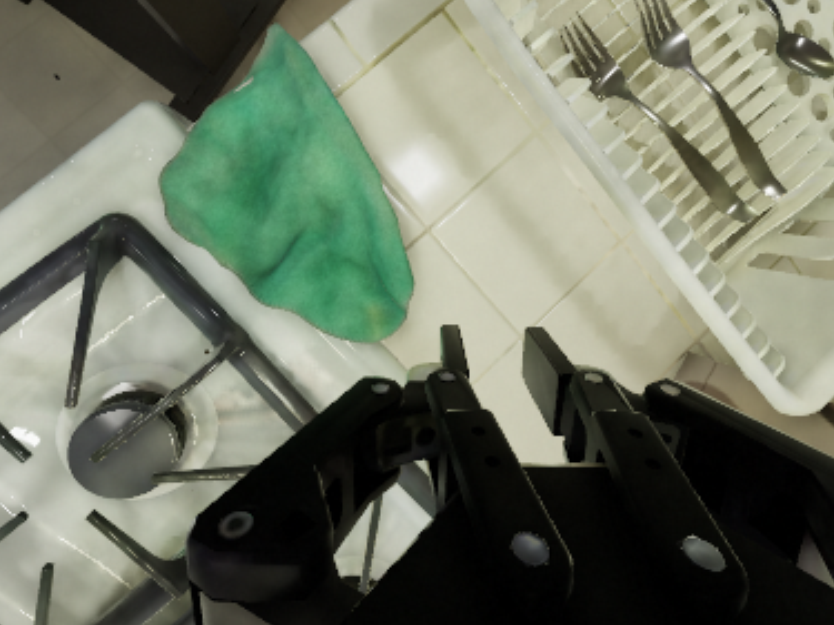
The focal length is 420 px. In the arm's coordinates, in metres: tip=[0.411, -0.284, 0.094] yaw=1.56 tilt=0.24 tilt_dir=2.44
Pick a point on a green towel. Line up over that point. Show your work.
Green towel: pixel (299, 243)
Spot straight below the gripper: (422, 293)
Error right in the picture ≈ -0.086 m
Error up in the picture ≈ 0.035 m
Picture right, in the arm's axes = (cos(yaw), sin(yaw)) = (cos(1.56), sin(1.56)) = (0.011, 1.000)
Picture up, in the arm's axes = (-sin(yaw), cos(yaw)) = (-1.000, 0.011)
Move = error right · picture right + error up · picture up = -0.086 · (0.011, 1.000) + 0.035 · (-1.000, 0.011) = (-0.036, -0.086) m
Goal = tip + move = (0.411, -0.284) + (-0.036, -0.086) = (0.375, -0.370) m
Distance to move = √((-0.036)² + (-0.086)²) = 0.093 m
Lined up before moving (within 0.02 m)? 0.093 ≥ 0.02, so no
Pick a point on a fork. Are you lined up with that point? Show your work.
Fork: pixel (755, 167)
Spot straight below the gripper: (422, 293)
Error right in the picture ≈ 0.244 m
Error up in the picture ≈ 0.099 m
Picture right, in the arm's axes = (cos(yaw), sin(yaw)) = (cos(1.56), sin(1.56)) = (0.011, 1.000)
Picture up, in the arm's axes = (-sin(yaw), cos(yaw)) = (-1.000, 0.011)
Move = error right · picture right + error up · picture up = 0.244 · (0.011, 1.000) + 0.099 · (-1.000, 0.011) = (-0.096, 0.245) m
Goal = tip + move = (0.411, -0.284) + (-0.096, 0.245) = (0.315, -0.039) m
Distance to move = √((-0.096)² + 0.245²) = 0.263 m
Lined up (within 0.02 m)? 0.263 ≥ 0.02, so no
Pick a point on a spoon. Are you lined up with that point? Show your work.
Spoon: pixel (790, 45)
Spot straight below the gripper: (422, 293)
Error right in the picture ≈ 0.285 m
Error up in the picture ≈ 0.198 m
Picture right, in the arm's axes = (cos(yaw), sin(yaw)) = (cos(1.56), sin(1.56)) = (0.011, 1.000)
Picture up, in the arm's axes = (-sin(yaw), cos(yaw)) = (-1.000, 0.011)
Move = error right · picture right + error up · picture up = 0.285 · (0.011, 1.000) + 0.198 · (-1.000, 0.011) = (-0.195, 0.287) m
Goal = tip + move = (0.411, -0.284) + (-0.195, 0.287) = (0.216, 0.003) m
Distance to move = √((-0.195)² + 0.287²) = 0.347 m
Lined up (within 0.02 m)? 0.347 ≥ 0.02, so no
